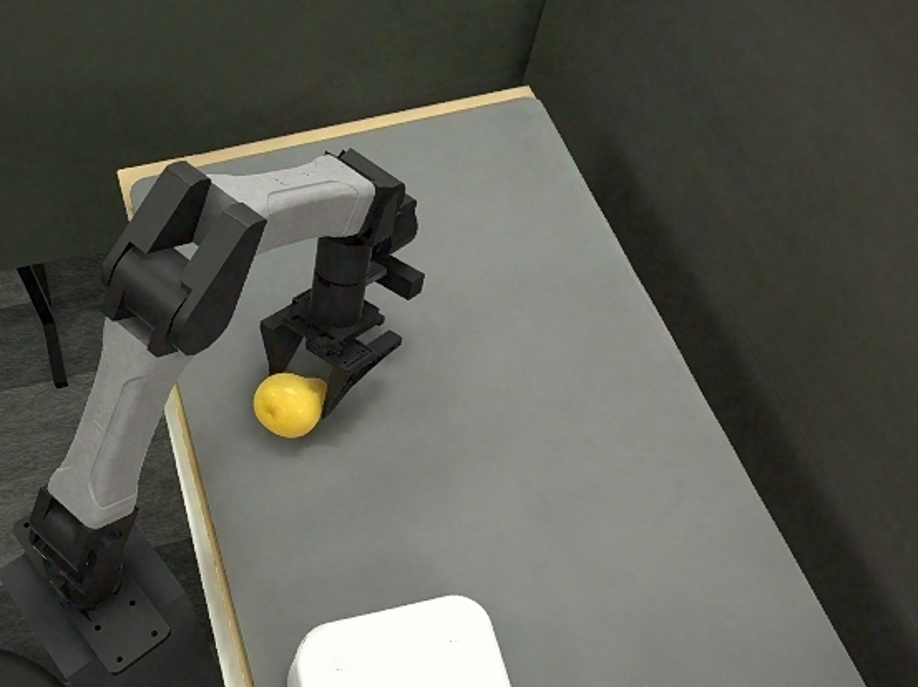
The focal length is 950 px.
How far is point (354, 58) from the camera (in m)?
1.66
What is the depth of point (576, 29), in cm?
155.9
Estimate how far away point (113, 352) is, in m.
0.77
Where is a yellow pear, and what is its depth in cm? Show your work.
Position in the image: (283, 414)
Opposite edges: (254, 398), (321, 411)
Size in the image = √((321 − 254)² + (411 − 398)²) = 68 px
Real size ≈ 7.5 cm
Distance from the camera = focal length × real size ÷ size in the image = 950 × 7.5 ÷ 68 = 104.8 cm
